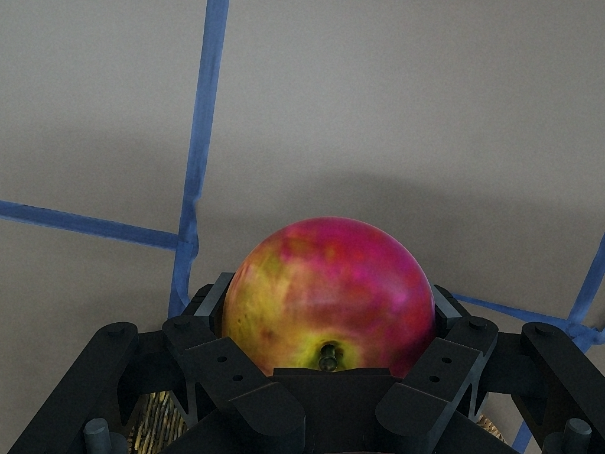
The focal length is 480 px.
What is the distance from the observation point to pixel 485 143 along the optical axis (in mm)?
257

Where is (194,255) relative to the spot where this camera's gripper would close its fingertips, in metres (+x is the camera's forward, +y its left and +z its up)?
(0.084, 0.071, 0.010)

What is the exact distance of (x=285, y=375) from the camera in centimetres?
12.6

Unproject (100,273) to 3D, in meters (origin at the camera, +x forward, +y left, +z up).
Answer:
(0.282, 0.119, -0.027)

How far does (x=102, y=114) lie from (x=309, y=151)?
11.1cm

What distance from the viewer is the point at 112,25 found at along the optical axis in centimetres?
23.9

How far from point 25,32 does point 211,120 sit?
3.99 inches

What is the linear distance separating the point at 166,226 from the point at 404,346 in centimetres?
17.1

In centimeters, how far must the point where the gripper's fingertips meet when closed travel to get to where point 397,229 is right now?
9.5

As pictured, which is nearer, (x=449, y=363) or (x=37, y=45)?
(x=449, y=363)

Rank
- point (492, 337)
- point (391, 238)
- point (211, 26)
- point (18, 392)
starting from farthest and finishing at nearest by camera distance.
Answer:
point (18, 392) → point (211, 26) → point (391, 238) → point (492, 337)

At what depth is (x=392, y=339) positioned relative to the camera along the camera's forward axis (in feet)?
0.47

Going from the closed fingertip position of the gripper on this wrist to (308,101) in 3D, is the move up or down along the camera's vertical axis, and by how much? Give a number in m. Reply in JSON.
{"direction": "up", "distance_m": 0.091}

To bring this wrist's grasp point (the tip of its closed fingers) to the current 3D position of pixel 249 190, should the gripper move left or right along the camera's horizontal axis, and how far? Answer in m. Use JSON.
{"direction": "left", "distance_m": 0.037}

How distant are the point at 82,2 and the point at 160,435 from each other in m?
0.26

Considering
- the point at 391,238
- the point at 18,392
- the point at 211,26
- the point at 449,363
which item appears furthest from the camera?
the point at 18,392

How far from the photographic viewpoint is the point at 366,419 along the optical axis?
109 millimetres

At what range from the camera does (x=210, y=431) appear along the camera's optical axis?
105mm

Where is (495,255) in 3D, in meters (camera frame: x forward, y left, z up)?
(0.277, -0.112, -0.017)

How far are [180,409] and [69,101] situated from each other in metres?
0.18

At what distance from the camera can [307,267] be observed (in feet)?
0.47

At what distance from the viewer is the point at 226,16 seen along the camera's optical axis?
0.24 meters

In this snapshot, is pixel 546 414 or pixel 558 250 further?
pixel 558 250

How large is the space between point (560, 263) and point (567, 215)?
0.03m

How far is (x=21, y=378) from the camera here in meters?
0.30

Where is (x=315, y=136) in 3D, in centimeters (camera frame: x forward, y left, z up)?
(25.6, -0.7, 4.9)

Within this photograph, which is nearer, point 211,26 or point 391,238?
point 391,238
